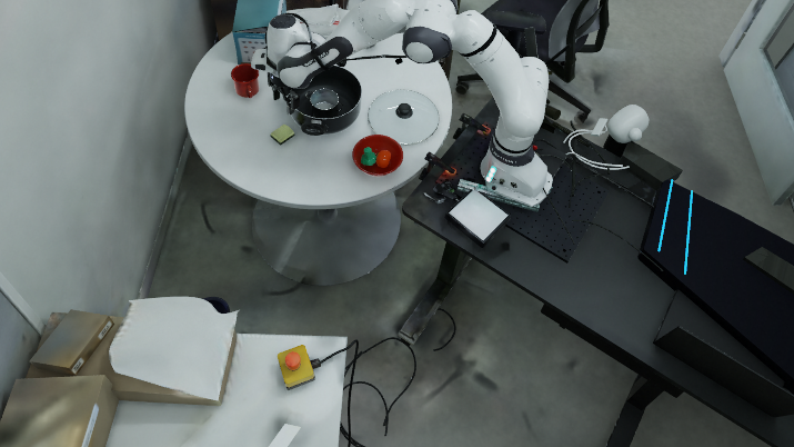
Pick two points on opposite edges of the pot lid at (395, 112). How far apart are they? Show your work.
True size ≈ 24.0 cm
Opposite edges: (373, 102), (435, 130)
Size in pixels = √((435 − 373)² + (130 − 102)²) = 68 px
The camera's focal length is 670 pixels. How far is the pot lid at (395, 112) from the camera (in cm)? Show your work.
Depth = focal length × true size ÷ size in pixels = 670 × 24.0 ÷ 68 = 236.5 cm
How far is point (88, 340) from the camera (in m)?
1.596
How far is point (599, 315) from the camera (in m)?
1.852
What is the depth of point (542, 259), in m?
1.937
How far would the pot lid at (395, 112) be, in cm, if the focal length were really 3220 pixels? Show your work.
Depth = focal length × true size ÷ size in pixels = 3220 × 24.0 ÷ 68 = 1136.5 cm
